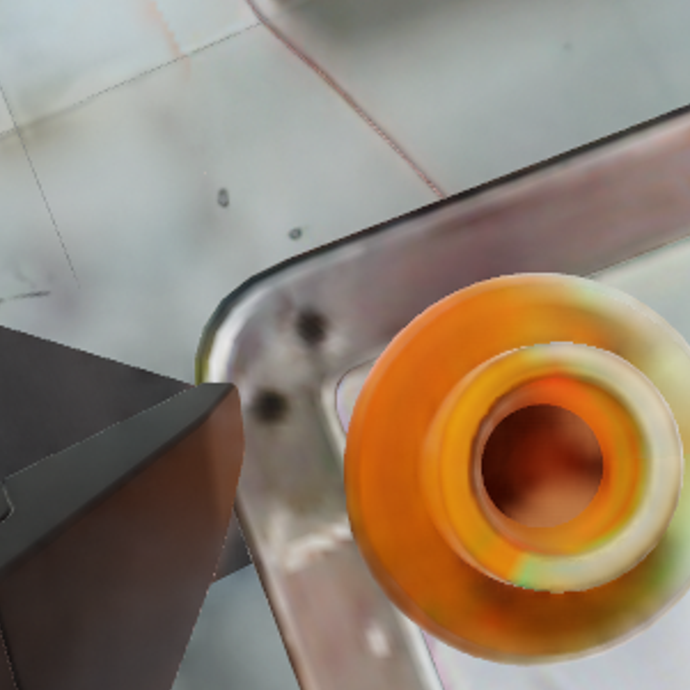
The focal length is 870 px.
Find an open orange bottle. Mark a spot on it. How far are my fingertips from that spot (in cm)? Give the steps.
Where the fingertips would meet: pixel (516, 425), depth ≈ 11.2 cm
Open orange bottle: pixel (484, 413), depth ≈ 7.2 cm
Forward = object depth - fingertip depth = 7.2 - 11.2 = -4.0 cm
Right of the fingertips ≈ -0.5 cm
Down from the fingertips ≈ -0.3 cm
Straight-line distance = sqrt(forward^2 + right^2 + down^2) = sqrt((-4.0)^2 + (-0.5)^2 + (-0.3)^2) = 4.0 cm
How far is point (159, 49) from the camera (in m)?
0.86
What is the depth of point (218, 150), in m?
0.85
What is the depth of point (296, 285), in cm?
17.3
